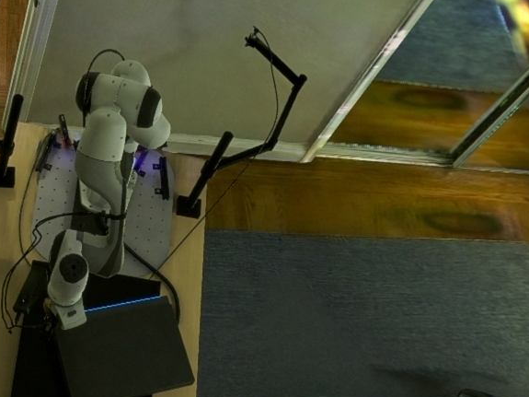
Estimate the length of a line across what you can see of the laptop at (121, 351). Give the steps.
Real size ≈ 34.7 cm
Endpoints: (60, 366), (182, 337)
Apparent size = √((182 − 60)² + (366 − 337)²) = 125 px
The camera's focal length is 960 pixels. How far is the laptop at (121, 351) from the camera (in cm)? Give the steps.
Distance from the camera = focal length × real size / apparent size = 960 × 34.7 / 125 = 266.5 cm
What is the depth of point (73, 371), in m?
2.52
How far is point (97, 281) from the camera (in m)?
2.72
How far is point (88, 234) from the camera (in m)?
2.40
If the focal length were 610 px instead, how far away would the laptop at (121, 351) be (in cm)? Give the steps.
Distance from the camera = focal length × real size / apparent size = 610 × 34.7 / 125 = 169.3 cm
